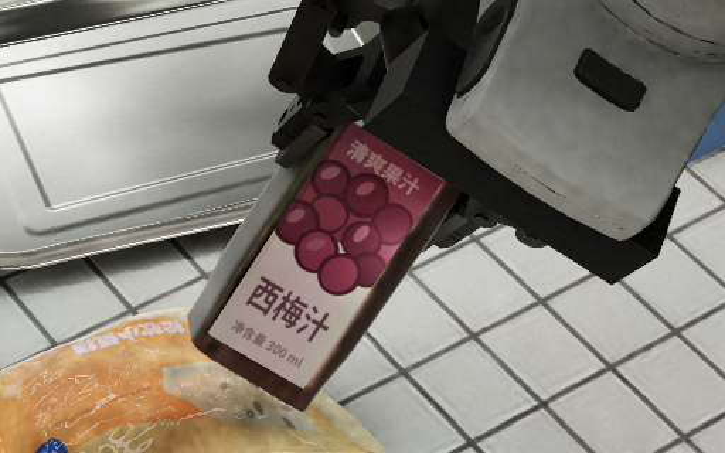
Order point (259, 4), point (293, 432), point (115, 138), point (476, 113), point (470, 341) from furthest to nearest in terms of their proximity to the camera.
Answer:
1. point (259, 4)
2. point (115, 138)
3. point (470, 341)
4. point (293, 432)
5. point (476, 113)

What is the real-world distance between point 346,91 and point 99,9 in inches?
14.53

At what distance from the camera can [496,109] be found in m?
0.583

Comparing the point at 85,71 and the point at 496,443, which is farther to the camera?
the point at 85,71

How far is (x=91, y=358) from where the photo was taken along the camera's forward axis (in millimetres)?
877

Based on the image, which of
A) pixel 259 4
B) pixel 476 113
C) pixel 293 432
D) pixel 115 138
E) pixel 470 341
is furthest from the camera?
pixel 259 4

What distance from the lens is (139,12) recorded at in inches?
42.31

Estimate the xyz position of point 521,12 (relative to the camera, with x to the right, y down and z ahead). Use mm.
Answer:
(44, -59, 589)

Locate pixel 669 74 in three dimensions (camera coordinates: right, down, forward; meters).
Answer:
(0.086, -0.043, 0.601)

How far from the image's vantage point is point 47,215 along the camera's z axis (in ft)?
3.180

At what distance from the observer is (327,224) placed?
75.3cm

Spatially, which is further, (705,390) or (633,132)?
(705,390)

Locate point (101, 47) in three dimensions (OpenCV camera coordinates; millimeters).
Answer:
(-129, -88, 1057)

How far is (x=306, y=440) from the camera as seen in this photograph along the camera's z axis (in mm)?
870

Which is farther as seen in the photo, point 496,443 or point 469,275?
point 469,275

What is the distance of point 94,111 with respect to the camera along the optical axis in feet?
3.355

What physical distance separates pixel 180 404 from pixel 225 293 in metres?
0.115

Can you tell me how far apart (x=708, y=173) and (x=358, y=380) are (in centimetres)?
21.6

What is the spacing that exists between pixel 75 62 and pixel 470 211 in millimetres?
350

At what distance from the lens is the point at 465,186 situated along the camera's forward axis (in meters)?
0.625

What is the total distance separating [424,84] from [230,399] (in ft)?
0.968

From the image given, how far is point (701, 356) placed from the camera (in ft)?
3.063

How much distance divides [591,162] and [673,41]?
41 millimetres
